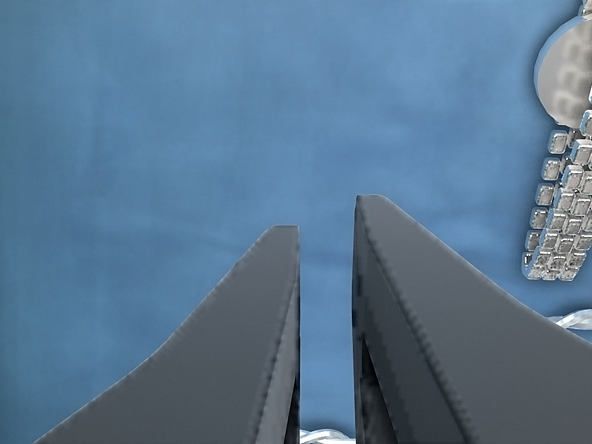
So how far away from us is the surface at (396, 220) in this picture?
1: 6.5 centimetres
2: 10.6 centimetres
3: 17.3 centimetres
1
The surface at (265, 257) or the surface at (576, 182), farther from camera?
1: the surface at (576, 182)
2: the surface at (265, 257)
1
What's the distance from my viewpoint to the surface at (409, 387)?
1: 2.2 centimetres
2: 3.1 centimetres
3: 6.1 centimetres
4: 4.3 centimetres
4
